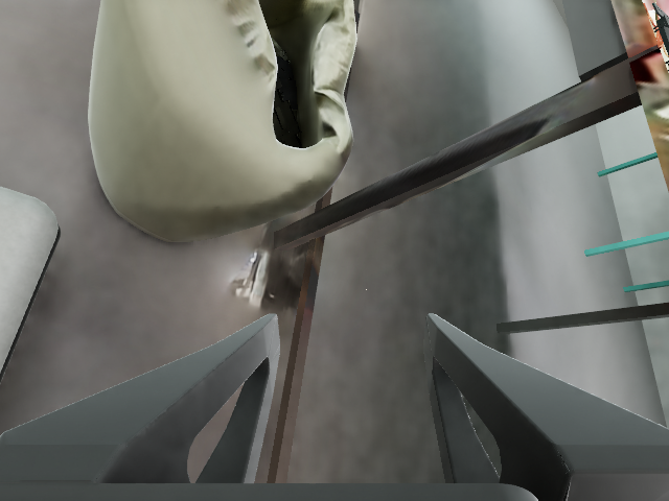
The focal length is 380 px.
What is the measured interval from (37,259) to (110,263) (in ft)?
0.700

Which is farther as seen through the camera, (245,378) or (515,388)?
(245,378)

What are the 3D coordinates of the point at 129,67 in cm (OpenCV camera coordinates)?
(-19.7, -17.7, 38.1)

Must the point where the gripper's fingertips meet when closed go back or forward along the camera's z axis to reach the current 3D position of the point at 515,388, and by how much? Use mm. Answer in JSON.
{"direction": "back", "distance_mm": 62}

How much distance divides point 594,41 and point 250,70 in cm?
40.6

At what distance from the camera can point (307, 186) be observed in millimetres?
479

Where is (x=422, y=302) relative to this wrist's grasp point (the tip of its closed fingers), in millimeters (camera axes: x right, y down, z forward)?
(287, 144, 1108)

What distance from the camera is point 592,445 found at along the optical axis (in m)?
0.046

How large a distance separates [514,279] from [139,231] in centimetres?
161.6

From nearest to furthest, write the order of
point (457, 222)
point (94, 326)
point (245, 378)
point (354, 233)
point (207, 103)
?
point (245, 378)
point (207, 103)
point (94, 326)
point (354, 233)
point (457, 222)

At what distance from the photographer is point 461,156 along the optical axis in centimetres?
51.7

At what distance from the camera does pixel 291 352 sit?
0.714m

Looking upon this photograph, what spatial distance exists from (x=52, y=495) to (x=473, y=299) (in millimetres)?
1532

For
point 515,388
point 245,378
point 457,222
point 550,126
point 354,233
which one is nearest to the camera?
point 515,388

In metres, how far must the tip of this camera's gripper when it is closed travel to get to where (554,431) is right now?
0.080

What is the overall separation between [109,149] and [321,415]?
26.53 inches

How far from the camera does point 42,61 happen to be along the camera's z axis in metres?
0.685

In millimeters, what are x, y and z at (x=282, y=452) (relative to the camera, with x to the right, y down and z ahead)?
(-83, 332, 630)

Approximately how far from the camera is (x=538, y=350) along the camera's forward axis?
5.738 feet

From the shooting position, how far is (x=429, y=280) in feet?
4.225

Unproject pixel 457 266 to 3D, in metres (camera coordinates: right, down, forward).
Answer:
(0.477, 0.063, 1.436)

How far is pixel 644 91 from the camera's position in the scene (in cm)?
34.4

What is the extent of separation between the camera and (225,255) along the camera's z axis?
816 millimetres

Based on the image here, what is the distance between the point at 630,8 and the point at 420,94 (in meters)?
1.254

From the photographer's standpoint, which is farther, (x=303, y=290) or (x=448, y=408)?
(x=303, y=290)

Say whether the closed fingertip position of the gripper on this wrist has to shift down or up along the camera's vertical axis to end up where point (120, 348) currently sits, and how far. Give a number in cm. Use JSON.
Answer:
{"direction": "down", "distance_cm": 13.5}

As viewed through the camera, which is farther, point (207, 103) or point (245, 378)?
point (207, 103)
